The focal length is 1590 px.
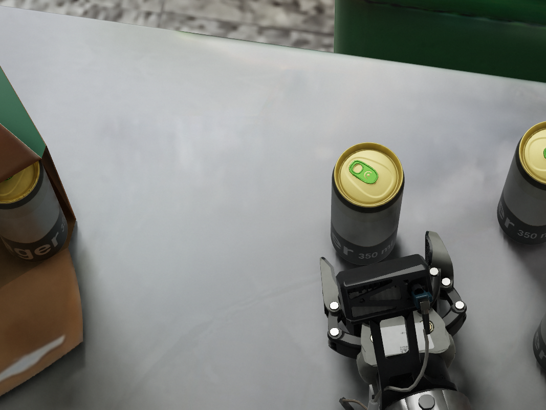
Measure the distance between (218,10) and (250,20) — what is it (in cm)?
5.2

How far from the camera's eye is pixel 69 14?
239.7 centimetres

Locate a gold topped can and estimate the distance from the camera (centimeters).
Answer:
(361, 194), 123.1 centimeters

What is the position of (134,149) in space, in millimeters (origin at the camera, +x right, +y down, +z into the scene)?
(-123, -49, 1412)

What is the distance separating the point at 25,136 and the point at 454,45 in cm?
82.1

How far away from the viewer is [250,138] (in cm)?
141.2

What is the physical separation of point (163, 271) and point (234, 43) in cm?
22.3

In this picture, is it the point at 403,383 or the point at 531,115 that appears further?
the point at 531,115

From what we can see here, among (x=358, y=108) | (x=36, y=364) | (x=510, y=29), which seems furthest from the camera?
(x=510, y=29)

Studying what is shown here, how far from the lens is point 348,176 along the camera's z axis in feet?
4.057

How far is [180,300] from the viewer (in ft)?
4.479

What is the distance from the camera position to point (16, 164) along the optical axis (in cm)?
120.8

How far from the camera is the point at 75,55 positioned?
4.737ft

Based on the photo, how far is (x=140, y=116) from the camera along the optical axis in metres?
1.422

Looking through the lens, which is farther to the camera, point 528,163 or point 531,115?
point 531,115

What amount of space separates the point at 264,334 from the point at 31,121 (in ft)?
0.920

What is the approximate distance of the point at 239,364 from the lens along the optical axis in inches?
52.97

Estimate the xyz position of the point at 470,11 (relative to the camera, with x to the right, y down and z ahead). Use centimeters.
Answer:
(22.7, -22.2, 182.8)
